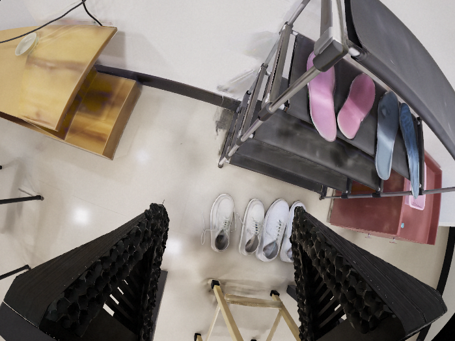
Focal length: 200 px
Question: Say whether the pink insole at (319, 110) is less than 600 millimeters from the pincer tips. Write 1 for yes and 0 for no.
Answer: 1

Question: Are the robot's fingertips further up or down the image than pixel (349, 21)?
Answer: down

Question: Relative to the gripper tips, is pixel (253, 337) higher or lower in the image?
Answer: lower

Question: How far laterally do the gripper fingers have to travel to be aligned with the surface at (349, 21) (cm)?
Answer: right 16.2 centimeters

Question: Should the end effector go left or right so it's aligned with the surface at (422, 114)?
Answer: right

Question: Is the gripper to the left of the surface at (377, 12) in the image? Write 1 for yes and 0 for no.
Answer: 1

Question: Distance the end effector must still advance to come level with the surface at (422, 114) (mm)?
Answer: 145 millimeters

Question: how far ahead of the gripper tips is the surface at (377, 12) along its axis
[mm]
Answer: 245 millimeters

